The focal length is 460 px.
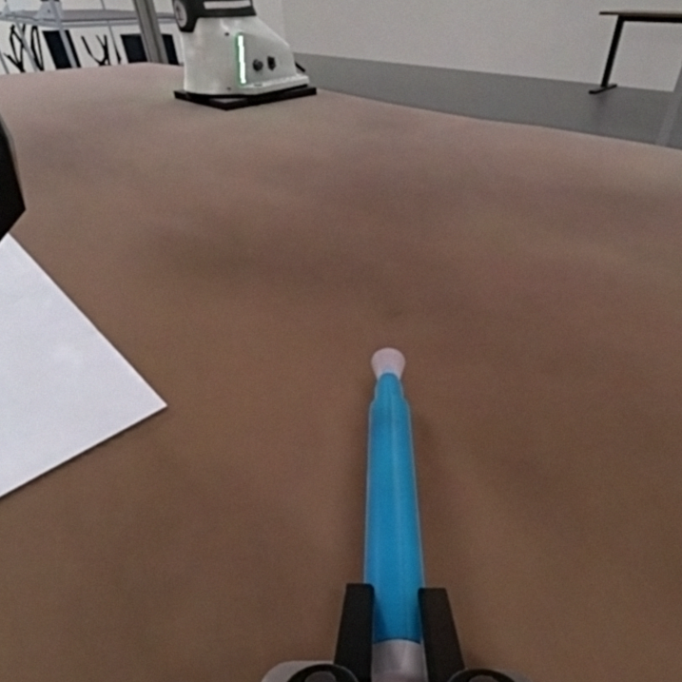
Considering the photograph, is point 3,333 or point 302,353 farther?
point 3,333

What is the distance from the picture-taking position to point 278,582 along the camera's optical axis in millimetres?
157

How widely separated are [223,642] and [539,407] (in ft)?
0.511

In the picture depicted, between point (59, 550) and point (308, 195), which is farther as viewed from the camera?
point (308, 195)

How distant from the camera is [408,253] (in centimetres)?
33.9

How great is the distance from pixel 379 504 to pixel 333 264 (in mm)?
226

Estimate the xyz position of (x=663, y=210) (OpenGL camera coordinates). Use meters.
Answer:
(0.289, 0.117, -0.382)

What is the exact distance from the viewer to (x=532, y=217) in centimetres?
38.2

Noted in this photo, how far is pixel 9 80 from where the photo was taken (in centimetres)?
107.2

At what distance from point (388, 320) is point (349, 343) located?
0.104ft

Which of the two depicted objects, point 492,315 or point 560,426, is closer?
point 560,426

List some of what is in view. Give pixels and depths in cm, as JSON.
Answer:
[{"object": "blue felt pen", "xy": [388, 573], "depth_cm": 11.0}]

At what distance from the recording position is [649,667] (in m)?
0.127

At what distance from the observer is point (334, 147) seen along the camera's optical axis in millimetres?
573

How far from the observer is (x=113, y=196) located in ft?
1.505

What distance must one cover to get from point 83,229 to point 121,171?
0.156 meters

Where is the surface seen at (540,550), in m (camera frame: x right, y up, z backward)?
(0.071, -0.073, -0.156)

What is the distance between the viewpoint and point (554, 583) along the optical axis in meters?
0.147
